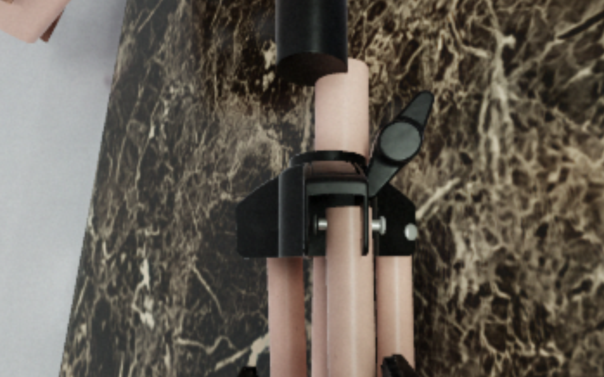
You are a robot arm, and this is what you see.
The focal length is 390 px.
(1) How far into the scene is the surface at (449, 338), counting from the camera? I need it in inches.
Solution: 5.5 inches
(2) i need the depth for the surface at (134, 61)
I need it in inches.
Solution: 12.1 inches
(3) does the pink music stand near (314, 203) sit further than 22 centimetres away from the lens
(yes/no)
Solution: No
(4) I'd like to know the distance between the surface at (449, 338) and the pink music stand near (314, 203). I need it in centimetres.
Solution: 7.6 centimetres
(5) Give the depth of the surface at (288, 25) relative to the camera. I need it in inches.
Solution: 4.8 inches
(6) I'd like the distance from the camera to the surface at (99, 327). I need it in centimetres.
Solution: 28.2 centimetres
